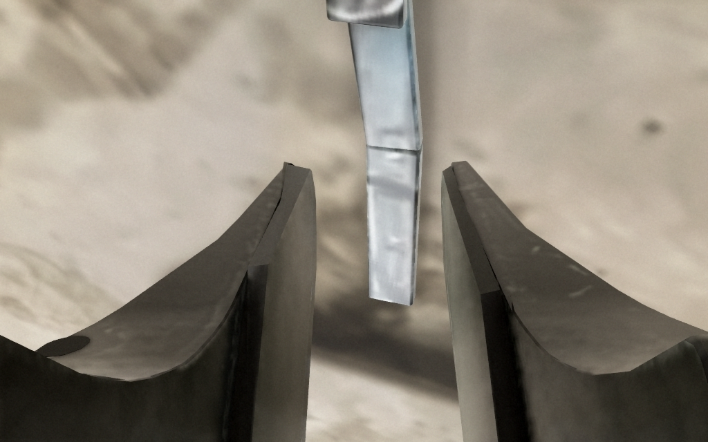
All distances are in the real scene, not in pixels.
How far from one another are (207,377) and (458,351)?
0.204 feet

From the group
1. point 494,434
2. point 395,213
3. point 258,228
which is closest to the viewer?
point 494,434

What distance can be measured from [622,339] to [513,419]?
0.02m

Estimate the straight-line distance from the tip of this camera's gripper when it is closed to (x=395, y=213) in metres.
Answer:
0.04

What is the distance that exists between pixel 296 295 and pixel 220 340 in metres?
0.04

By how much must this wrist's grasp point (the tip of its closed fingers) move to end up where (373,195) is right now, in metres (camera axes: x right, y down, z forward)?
(0.001, 0.005, 0.035)

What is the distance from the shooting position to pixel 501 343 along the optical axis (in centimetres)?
8.8

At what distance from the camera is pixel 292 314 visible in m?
0.12

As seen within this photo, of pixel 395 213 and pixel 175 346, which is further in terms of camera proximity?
pixel 395 213

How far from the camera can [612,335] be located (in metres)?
0.07

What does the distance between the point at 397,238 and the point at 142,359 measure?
0.391ft

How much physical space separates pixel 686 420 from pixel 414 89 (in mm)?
121

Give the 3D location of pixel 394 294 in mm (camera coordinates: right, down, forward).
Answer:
(10, 18, 202)

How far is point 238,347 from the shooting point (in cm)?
9.3

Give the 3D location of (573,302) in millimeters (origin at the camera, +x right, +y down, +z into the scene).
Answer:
(23, 8, 84)

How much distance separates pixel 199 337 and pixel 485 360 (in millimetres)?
32

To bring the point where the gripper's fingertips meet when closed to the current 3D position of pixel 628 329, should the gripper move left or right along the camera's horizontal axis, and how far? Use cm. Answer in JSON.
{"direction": "right", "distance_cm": 2.2}

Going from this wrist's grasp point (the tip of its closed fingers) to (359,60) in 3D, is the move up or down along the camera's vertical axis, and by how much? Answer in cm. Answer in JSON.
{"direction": "up", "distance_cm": 1.9}

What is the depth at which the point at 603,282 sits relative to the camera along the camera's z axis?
8.9 cm

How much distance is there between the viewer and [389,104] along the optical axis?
0.16 metres

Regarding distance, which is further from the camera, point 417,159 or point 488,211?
point 417,159

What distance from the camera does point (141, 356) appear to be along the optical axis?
0.07 metres

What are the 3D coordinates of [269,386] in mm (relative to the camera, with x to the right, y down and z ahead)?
(-10, 20, 98)

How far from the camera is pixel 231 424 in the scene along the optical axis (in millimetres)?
88

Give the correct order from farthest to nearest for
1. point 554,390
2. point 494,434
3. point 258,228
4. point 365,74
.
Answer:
point 365,74, point 258,228, point 494,434, point 554,390

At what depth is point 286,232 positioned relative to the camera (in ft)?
0.36

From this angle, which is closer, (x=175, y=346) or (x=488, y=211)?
(x=175, y=346)
